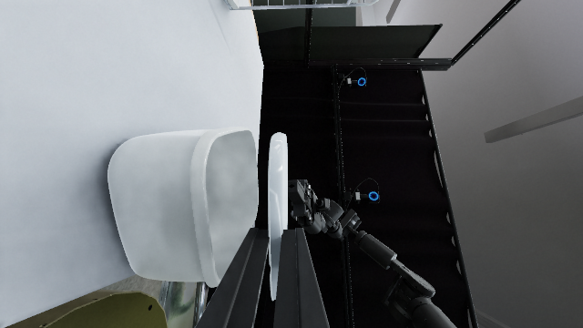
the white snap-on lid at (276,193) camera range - 0.09 m.
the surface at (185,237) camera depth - 0.10 m.
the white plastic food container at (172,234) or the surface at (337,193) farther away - The surface at (337,193).
